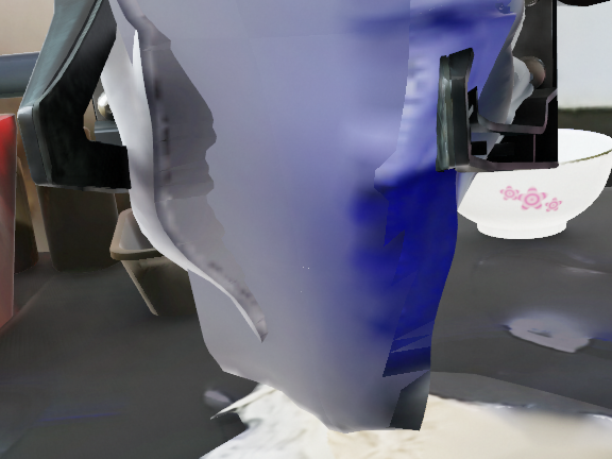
> How far away from the viewer does the spot at column 278, row 38 sit in meters? Tell me briefly.
Somewhere near 0.143 meters.
> What's the camera depth reading for the spot at column 359, row 200 in meters? Tell me briefly.
0.149 meters from the camera.
> Which one is farther, camera-wise: the spot at column 89, row 180 or the spot at column 16, row 231? Tell me briefly.
The spot at column 16, row 231 is the farther one.
> Distance, the spot at column 89, row 180 to the spot at column 359, row 200 in meters? Tell me briefly.
The distance is about 0.050 meters.
